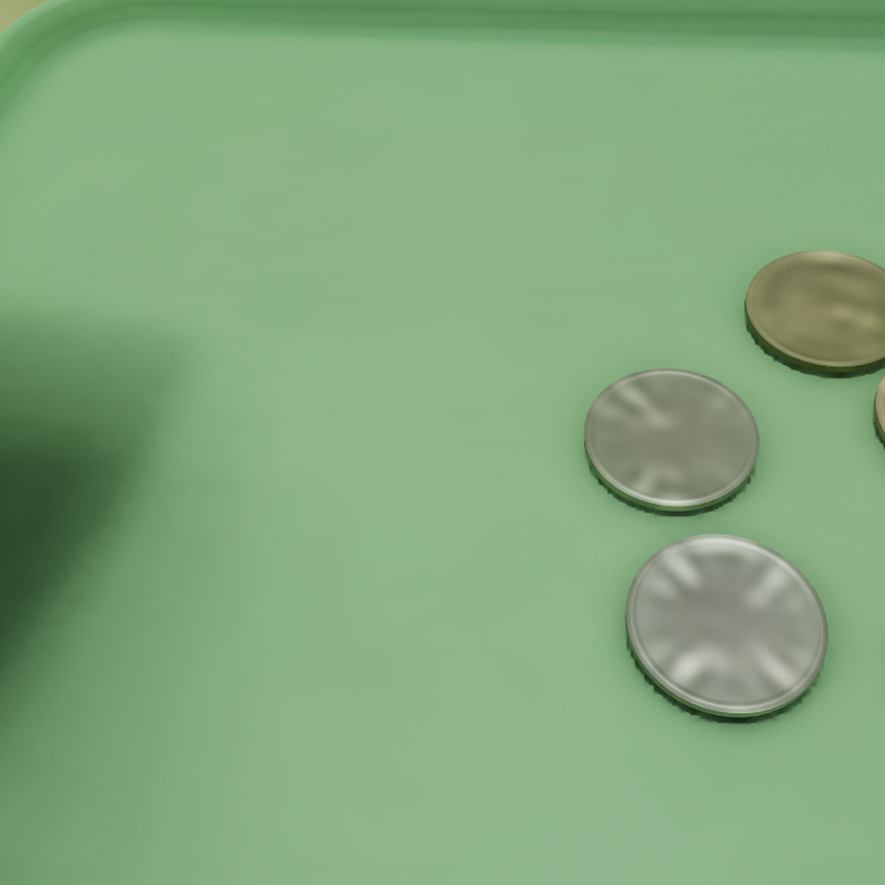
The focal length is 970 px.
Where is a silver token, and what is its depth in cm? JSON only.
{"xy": [685, 610], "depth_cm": 12.1}
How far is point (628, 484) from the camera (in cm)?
13.3
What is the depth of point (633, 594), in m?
0.123
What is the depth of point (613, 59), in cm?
19.2
